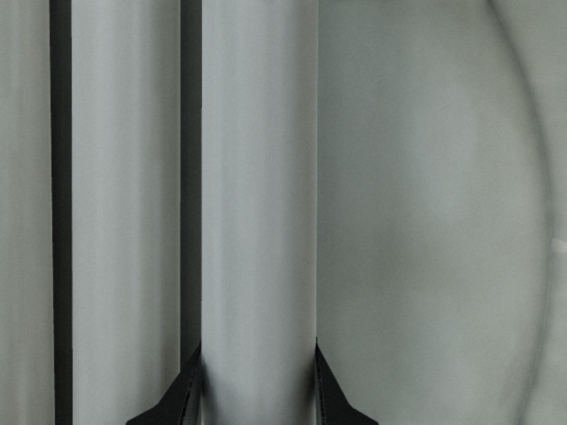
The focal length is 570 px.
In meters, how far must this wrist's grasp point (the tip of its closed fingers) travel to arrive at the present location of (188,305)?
0.037

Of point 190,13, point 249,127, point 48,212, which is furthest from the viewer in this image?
point 190,13

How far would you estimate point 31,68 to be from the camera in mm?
148

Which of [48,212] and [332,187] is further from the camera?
[332,187]

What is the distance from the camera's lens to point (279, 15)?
0.131 m

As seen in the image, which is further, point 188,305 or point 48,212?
point 188,305

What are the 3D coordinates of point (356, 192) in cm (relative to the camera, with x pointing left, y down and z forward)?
(-2.4, -0.7, 18.9)

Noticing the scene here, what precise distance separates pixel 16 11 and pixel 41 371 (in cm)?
9.4

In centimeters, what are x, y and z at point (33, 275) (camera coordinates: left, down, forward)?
(6.6, 1.7, 14.9)

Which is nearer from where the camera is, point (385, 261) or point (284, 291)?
point (284, 291)

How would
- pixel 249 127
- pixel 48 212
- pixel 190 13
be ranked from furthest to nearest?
pixel 190 13, pixel 48 212, pixel 249 127

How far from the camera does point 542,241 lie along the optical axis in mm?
203

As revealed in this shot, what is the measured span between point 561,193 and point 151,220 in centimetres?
14.0

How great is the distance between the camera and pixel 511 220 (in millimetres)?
201

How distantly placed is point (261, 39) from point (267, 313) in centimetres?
6.4

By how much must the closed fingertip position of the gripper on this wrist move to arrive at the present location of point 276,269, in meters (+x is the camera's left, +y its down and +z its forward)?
(-0.005, -0.022, -0.019)

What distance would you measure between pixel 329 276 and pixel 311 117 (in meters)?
0.067

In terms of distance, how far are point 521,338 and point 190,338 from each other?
0.117m

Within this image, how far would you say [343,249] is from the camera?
0.620 ft

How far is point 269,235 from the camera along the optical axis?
0.433 feet

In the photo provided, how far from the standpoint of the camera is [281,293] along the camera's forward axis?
0.133m

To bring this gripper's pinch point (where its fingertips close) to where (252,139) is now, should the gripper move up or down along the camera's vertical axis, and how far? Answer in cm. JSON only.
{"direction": "up", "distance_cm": 5.2}

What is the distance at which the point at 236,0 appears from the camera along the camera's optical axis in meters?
0.131

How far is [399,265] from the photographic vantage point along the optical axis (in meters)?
0.193

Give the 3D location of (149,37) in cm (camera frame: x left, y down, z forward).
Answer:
(3.5, -4.6, 14.9)

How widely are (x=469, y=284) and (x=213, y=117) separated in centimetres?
11.4

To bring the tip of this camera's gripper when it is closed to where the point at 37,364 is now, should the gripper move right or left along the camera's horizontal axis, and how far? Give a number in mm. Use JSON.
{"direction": "left", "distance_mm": 59}
